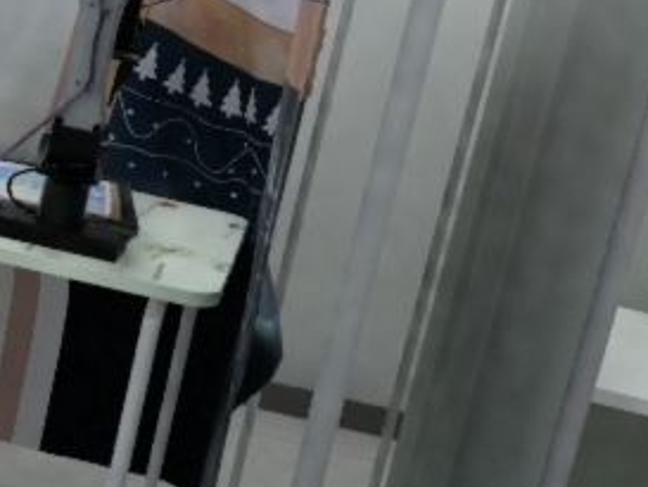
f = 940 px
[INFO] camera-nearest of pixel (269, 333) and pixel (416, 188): pixel (269, 333)
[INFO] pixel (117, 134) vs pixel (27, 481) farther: pixel (27, 481)
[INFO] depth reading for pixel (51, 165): 126 centimetres
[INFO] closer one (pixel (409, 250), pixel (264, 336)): pixel (264, 336)
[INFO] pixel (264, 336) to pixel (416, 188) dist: 143 centimetres
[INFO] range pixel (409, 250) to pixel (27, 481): 126 centimetres
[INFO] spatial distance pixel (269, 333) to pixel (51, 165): 43 centimetres
